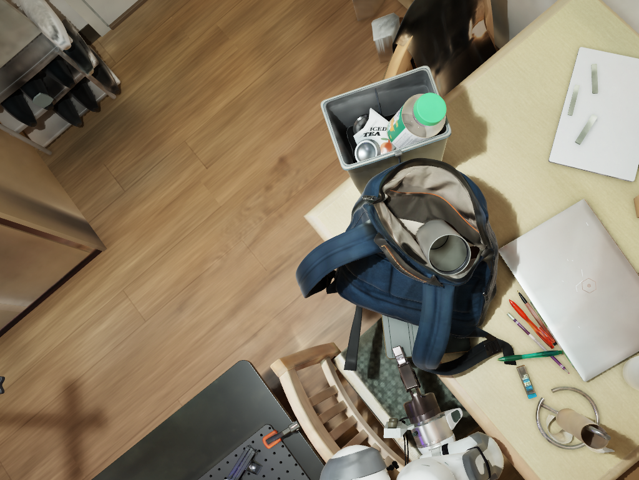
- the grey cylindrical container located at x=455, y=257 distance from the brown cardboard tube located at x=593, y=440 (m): 0.43
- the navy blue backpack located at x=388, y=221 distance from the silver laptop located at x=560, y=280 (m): 0.48
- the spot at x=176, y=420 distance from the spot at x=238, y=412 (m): 0.16
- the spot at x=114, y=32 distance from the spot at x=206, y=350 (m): 1.35
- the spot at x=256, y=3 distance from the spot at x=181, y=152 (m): 0.66
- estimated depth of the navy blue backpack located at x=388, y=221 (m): 1.30
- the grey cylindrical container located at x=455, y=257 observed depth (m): 1.31
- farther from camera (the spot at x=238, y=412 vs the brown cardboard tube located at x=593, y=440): spot at x=238, y=412
